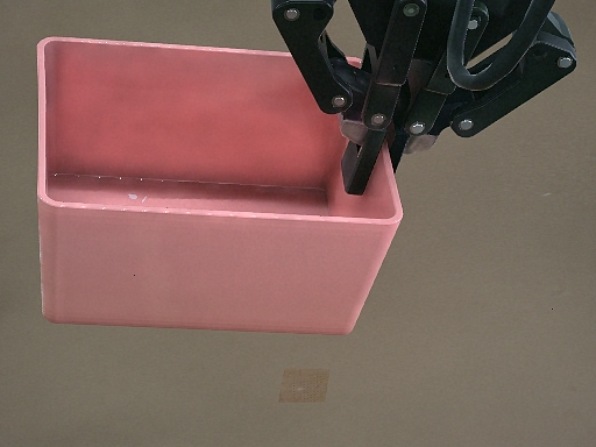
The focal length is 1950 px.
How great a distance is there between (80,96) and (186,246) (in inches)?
4.25

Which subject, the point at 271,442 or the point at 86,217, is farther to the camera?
the point at 271,442

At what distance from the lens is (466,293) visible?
42.03 inches

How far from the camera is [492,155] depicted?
3.771 ft

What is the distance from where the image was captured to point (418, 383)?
1023mm

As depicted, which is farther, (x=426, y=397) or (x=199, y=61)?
(x=426, y=397)

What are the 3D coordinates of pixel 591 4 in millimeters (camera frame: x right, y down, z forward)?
(188, -140, 1245)

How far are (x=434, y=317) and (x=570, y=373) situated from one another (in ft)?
0.28

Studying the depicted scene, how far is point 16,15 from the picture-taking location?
4.321 feet

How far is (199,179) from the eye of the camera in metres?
0.86

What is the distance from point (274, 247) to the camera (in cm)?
76.5

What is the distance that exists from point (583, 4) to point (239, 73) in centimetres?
46.7

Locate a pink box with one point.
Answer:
[172, 175]

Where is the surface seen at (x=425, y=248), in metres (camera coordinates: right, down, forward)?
(0.072, 0.014, 1.098)

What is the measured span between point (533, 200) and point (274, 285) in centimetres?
36.6

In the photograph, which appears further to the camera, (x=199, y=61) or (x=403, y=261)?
(x=403, y=261)

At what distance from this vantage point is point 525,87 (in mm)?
775

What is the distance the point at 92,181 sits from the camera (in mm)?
855
